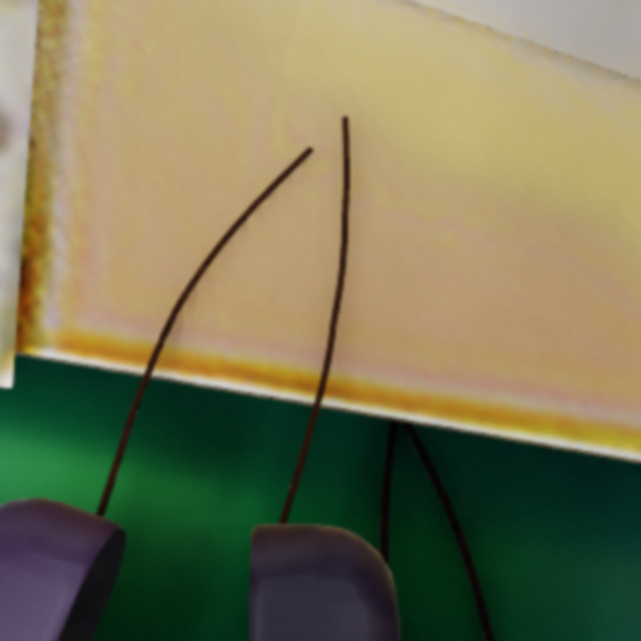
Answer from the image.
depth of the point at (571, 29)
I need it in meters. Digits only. 0.26
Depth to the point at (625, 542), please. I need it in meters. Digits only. 0.27
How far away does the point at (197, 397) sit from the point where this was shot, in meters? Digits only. 0.28
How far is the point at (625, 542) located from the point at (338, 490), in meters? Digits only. 0.10
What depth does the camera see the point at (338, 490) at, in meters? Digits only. 0.27
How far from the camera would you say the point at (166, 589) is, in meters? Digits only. 0.26
